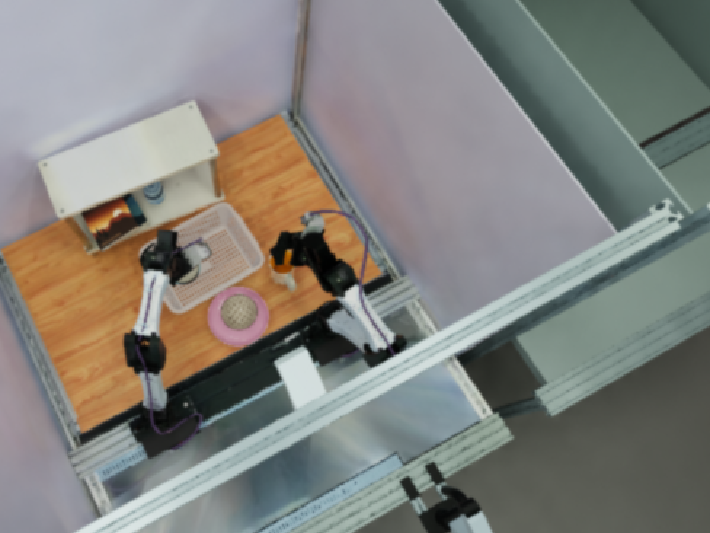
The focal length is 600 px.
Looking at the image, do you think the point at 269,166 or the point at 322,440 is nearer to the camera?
the point at 322,440

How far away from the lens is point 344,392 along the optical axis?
87.2 centimetres

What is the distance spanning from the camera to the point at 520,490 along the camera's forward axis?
2626mm

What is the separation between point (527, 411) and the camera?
2100mm

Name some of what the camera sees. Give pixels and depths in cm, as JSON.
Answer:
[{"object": "white shelf rack", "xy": [89, 184], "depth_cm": 163.9}, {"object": "white plastic bin", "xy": [220, 208], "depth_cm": 194.3}]

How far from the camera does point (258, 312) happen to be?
1.93 m

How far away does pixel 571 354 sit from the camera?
204.8cm

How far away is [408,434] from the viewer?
187.4 centimetres

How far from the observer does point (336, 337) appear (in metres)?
1.92

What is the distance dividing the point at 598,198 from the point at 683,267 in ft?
3.41

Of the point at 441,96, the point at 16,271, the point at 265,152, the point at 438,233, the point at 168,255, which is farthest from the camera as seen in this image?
the point at 265,152

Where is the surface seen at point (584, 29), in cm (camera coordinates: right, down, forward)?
(81.6, -86.8, 248.9)

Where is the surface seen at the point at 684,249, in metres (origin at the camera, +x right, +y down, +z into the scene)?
(1.060, -0.044, 2.231)

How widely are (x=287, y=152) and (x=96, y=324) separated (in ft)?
2.94

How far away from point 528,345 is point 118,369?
4.338ft

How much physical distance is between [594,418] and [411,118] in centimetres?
182.0

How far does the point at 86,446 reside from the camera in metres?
1.71

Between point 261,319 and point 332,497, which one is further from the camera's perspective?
point 261,319
